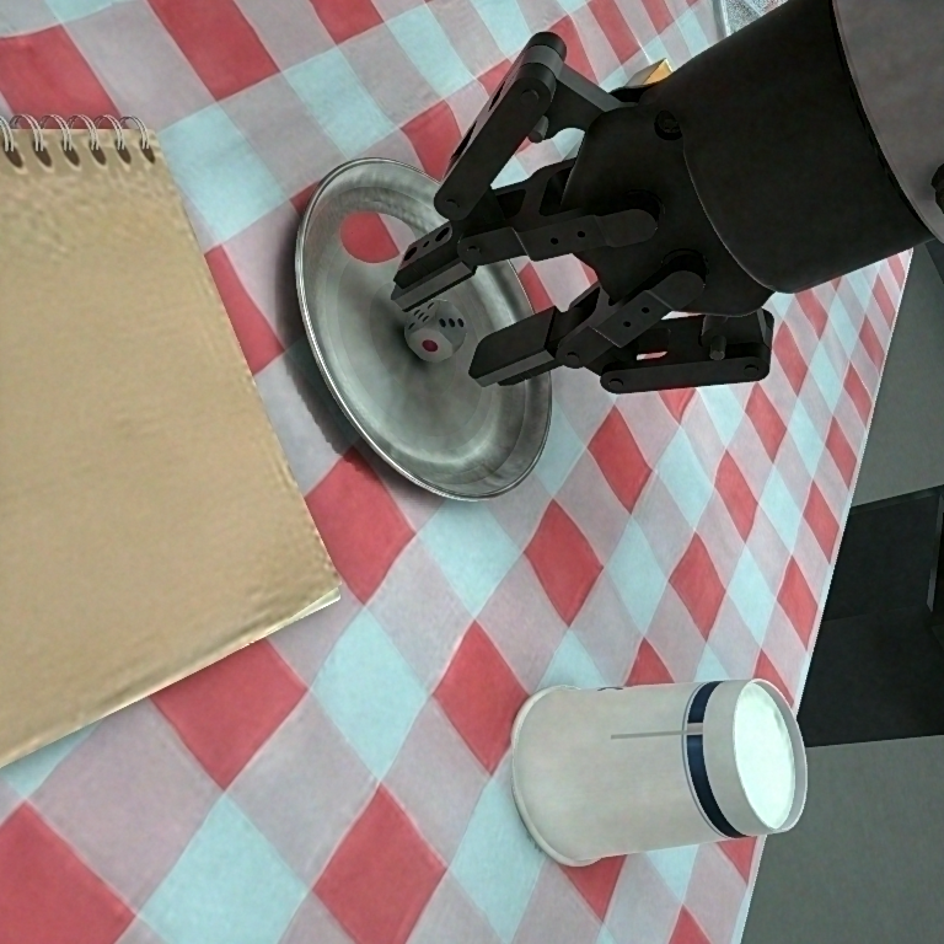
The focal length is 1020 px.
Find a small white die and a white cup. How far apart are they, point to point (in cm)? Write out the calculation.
Small white die: at (440, 317), depth ≈ 38.4 cm
White cup: at (628, 763), depth ≈ 35.1 cm
Gap across the image ≈ 17.1 cm
Depth gap = 38.4 - 35.1 = 3.3 cm
Total distance = √(gap across the image² + depth gap²) = √(17.1² + 3.3²) = 17.4 cm
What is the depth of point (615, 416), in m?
0.496
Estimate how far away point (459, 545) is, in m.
0.387
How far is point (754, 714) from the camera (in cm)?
35.6
